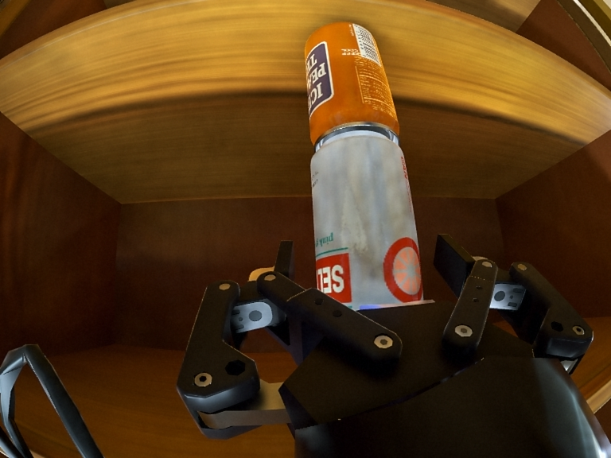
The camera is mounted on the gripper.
From the end effector's own viewpoint, up or down to point at the spot at (445, 125)? up
my fingertips and the spot at (11, 118), less than 20 cm apart? No
What distance lies between the spot at (410, 36) and the tips of the gripper in cm? 17.5
Would the gripper have to move left or right to meet the spot at (445, 125)? right
